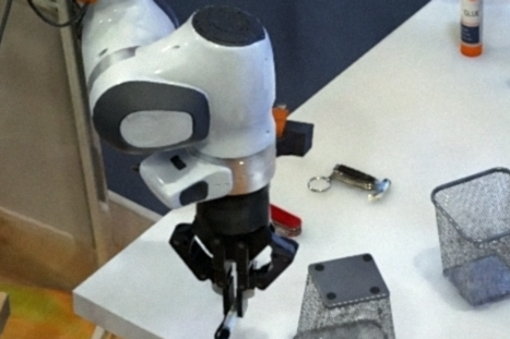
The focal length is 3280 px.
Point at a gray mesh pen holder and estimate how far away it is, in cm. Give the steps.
Pixel: (493, 281)
Edge pixels: (473, 174), (494, 303)
Span in pixels = √((494 - 473)² + (303 - 174)²) = 131 px
True span ≈ 13.7 cm
Depth = focal length · true span / span in pixels = 3280 · 13.7 / 131 = 343.0 cm
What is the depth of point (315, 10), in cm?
410.9
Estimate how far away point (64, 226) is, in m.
4.29
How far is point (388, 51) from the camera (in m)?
3.74
